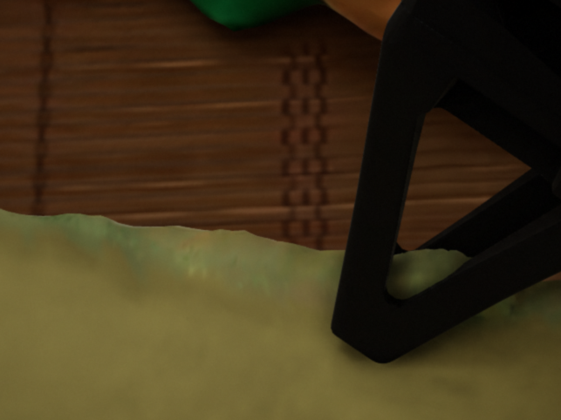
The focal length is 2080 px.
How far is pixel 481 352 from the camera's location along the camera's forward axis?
44.9 cm

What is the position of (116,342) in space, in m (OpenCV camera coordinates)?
(-0.036, 0.030, 0.463)

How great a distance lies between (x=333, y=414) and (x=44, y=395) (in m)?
0.064

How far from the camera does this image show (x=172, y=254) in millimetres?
471

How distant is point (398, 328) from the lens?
44.7 cm

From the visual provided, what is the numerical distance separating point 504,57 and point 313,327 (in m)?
0.085

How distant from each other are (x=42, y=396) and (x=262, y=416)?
0.050 metres

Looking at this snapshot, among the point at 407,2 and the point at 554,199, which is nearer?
the point at 407,2

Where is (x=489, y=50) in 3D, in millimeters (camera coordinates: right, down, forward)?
(41, -31, 407)

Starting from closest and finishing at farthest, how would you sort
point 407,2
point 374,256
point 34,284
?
point 407,2 < point 374,256 < point 34,284

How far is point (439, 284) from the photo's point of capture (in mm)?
441

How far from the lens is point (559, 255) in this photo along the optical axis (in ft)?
1.392

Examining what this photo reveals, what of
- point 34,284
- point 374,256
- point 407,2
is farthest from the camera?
point 34,284

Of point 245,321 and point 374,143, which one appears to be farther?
point 245,321

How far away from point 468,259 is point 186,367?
6.7 centimetres

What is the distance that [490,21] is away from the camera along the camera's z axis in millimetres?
406

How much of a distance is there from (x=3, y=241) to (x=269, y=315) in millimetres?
66

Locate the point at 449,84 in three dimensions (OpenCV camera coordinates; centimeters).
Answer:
(3.4, -2.5, 41.3)

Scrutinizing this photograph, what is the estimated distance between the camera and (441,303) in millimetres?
441

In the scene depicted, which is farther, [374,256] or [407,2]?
[374,256]

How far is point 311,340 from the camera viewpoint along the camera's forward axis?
1.502 ft

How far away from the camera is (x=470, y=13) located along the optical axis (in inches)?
15.98

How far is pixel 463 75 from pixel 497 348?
2.73 inches
